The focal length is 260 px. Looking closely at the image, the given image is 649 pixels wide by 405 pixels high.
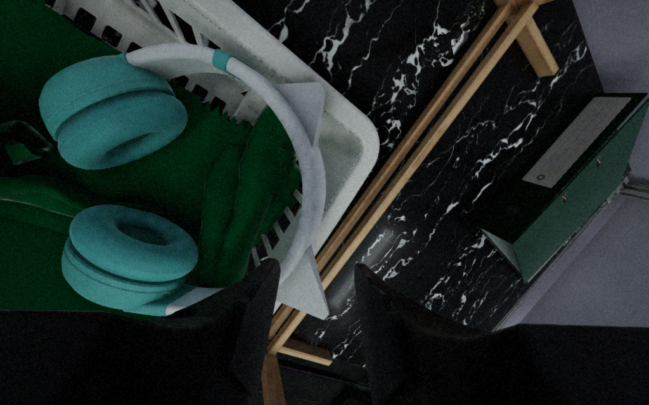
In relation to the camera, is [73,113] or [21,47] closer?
[73,113]

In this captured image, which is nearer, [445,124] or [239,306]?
[239,306]

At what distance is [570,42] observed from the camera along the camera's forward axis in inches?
16.24

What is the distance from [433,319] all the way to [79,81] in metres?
0.206

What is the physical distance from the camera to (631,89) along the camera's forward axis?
47.2 cm

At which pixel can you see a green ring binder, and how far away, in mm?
[550, 219], 461 mm

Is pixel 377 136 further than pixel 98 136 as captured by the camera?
Yes

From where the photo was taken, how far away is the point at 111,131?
147mm

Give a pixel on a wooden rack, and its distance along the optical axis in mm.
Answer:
(525, 30), 356 mm

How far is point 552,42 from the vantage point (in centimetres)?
40.2

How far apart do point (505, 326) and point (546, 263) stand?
0.730 ft

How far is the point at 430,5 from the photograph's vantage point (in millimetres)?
323

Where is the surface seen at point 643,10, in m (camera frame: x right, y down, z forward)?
(0.453, -0.273, 0.365)

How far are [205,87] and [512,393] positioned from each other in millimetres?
310

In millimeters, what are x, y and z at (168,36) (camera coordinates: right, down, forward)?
(-145, -155, 240)

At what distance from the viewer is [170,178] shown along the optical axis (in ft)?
0.716

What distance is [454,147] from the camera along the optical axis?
410mm

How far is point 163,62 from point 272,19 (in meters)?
0.165

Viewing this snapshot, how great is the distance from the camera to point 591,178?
46.2cm
